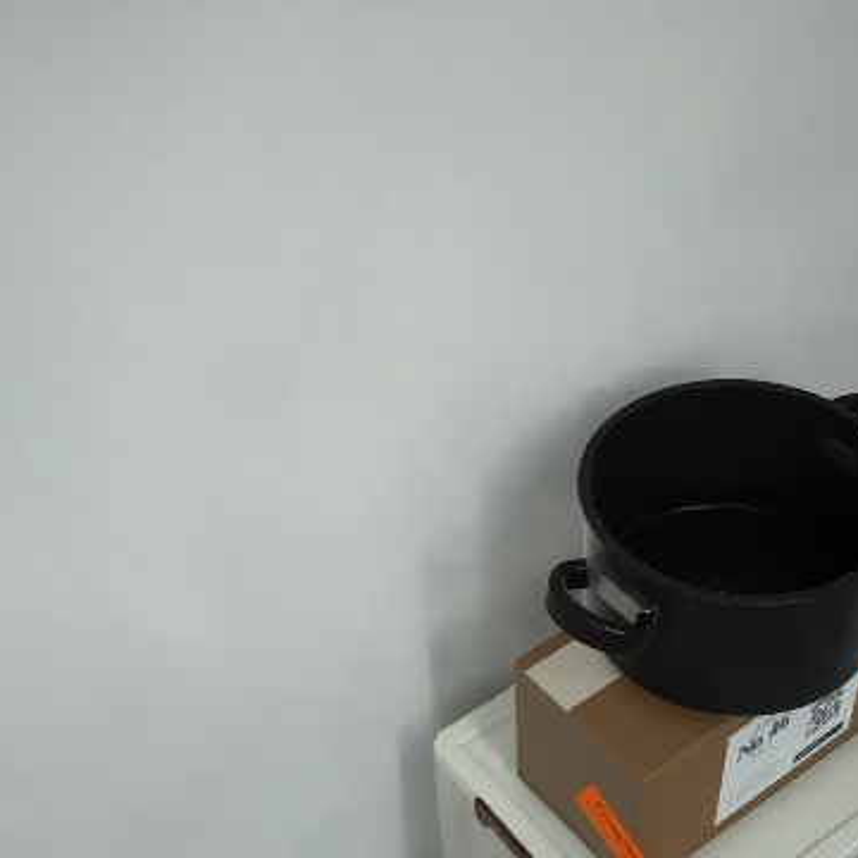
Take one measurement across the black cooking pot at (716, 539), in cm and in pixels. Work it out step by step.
Physical size ≈ 26.8 cm
Edge pixels: (684, 707), (775, 384)
Apparent size = sqrt((775 - 684)^2 + (707 - 384)^2) = 336 px
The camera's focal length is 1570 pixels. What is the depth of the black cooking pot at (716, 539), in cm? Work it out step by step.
Distance = focal length * physical size / apparent size = 1570 * 26.8 / 336 = 125.2 cm
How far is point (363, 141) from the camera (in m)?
1.045
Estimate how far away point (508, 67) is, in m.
1.076
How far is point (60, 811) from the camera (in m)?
1.255
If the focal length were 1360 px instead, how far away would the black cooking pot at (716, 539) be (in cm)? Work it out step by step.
Distance = focal length * physical size / apparent size = 1360 * 26.8 / 336 = 108.5 cm
